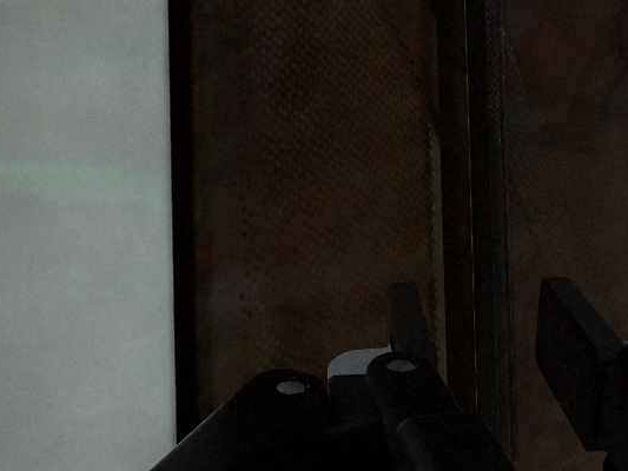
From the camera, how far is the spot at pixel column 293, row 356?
Estimated at 19.0 centimeters.
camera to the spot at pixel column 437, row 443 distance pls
9.6 centimeters from the camera.
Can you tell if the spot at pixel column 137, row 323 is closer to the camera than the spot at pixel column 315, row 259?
yes
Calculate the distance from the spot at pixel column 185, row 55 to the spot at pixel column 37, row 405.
Roughly 8.2 centimeters in a straight line.
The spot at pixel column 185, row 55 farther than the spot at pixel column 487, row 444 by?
About 7.2 centimeters further away.
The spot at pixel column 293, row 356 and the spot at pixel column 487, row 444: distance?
That's roughly 9.8 centimeters.
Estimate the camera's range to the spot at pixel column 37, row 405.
Maybe 12.7 centimeters.
